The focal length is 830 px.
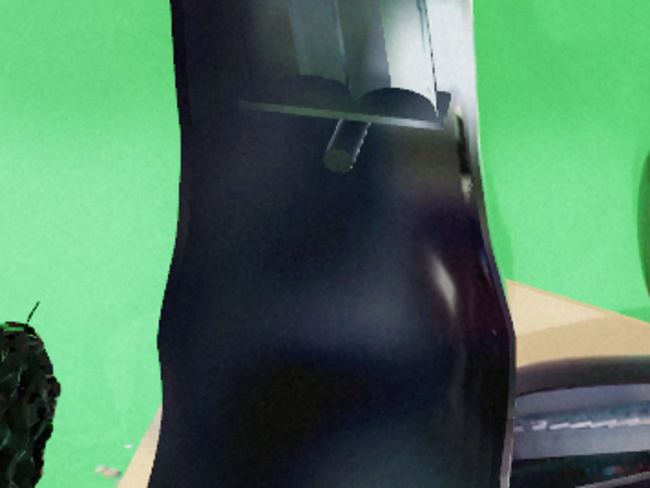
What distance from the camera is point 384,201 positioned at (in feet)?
0.550

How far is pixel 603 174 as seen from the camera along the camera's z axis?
0.164 metres

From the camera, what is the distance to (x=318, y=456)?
0.176m

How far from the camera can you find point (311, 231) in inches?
6.68

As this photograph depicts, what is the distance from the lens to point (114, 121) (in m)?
0.166

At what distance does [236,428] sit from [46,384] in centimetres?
7.2

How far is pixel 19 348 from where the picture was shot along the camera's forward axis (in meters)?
0.099

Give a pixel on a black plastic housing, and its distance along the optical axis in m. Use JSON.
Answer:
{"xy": [335, 384], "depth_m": 0.178}

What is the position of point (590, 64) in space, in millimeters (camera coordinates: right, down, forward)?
(50, -34, 149)

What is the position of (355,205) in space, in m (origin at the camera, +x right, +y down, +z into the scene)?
(0.006, -0.008, 0.168)

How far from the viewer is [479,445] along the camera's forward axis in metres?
0.176

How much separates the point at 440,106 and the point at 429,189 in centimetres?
2.6

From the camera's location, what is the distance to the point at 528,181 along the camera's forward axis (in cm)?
16.7

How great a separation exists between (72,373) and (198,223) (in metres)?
0.073

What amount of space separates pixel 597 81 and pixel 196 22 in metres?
0.075
